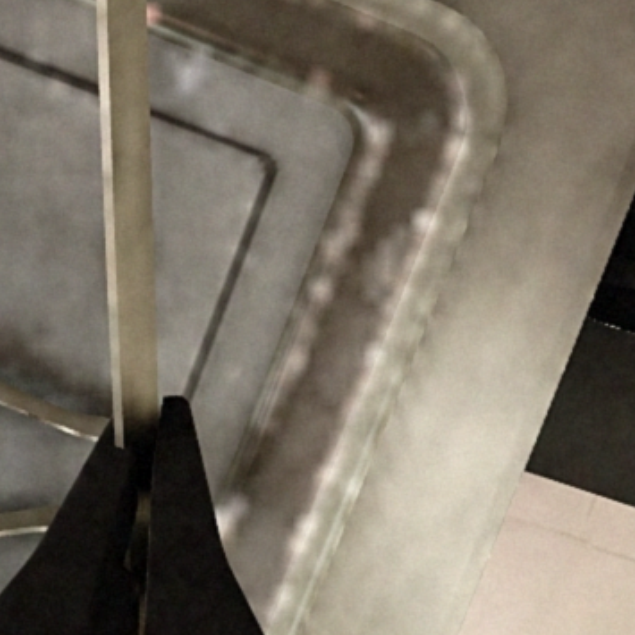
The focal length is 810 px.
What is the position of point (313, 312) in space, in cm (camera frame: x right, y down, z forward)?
(-0.2, -0.2, 26.3)

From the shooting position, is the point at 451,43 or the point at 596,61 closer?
the point at 451,43

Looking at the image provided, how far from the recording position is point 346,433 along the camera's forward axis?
23.6 cm

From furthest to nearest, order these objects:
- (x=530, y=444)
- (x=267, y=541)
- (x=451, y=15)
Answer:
1. (x=530, y=444)
2. (x=267, y=541)
3. (x=451, y=15)

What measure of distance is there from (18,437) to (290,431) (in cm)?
8.8

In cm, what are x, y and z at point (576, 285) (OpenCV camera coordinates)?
(8.6, -1.1, 28.2)

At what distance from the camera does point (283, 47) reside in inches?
9.45

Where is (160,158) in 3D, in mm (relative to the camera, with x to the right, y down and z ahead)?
(-49, -50, 247)

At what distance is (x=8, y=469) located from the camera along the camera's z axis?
10.05 inches

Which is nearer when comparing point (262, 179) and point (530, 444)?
point (262, 179)

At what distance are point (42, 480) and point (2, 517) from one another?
0.017 meters

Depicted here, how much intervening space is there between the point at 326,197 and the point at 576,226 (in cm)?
8.5

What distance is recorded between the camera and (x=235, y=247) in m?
0.256

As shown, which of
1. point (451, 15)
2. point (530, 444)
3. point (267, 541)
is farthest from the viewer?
point (530, 444)

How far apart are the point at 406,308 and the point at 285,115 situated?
74mm

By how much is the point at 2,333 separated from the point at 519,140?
17.9 cm

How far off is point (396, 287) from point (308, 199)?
0.047 metres

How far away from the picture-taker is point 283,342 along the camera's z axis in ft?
0.873

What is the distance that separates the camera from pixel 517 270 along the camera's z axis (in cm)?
27.7

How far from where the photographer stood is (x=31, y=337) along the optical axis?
249mm

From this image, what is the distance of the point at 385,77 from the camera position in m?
0.241

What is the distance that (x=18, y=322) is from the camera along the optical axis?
24.8cm
